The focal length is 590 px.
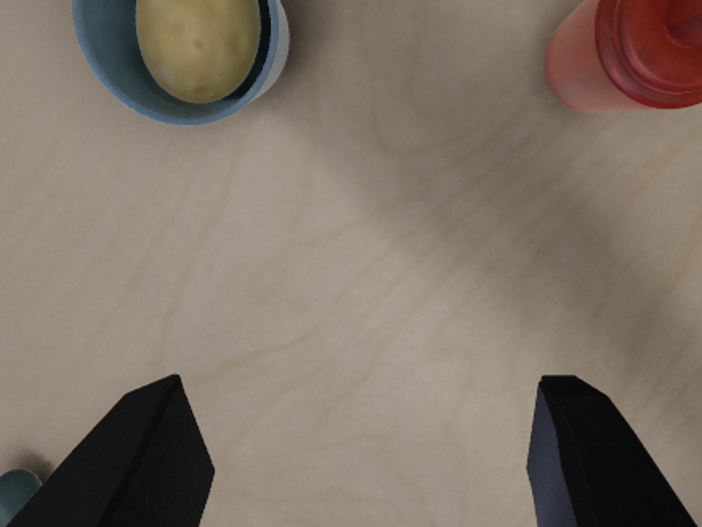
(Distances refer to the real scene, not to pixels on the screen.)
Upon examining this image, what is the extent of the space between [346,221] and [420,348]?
59 millimetres

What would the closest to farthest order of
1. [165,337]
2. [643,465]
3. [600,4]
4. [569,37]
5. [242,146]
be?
[643,465] < [600,4] < [569,37] < [242,146] < [165,337]

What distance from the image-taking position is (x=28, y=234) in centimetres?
24.2

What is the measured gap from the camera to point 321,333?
0.781 feet

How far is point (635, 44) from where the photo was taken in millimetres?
111

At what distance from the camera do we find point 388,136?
0.700 feet

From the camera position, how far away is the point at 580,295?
8.64 inches

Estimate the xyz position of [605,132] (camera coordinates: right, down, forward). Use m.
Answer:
(0.092, -0.047, 0.202)

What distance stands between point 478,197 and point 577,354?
7.6 cm

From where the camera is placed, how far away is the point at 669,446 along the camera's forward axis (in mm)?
232

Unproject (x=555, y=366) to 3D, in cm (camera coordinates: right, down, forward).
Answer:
(8.3, 4.1, 22.9)

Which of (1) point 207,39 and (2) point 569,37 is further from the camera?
(1) point 207,39

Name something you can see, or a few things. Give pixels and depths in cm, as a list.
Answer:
- yellow potato [197,2]: 17.2 cm
- red squeeze bottle [601,63]: 12.0 cm

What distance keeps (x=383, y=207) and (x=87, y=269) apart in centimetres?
11.8

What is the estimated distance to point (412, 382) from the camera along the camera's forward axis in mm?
239

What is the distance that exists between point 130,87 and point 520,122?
127 millimetres

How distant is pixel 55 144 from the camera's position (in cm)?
23.1

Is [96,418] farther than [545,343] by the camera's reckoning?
Yes
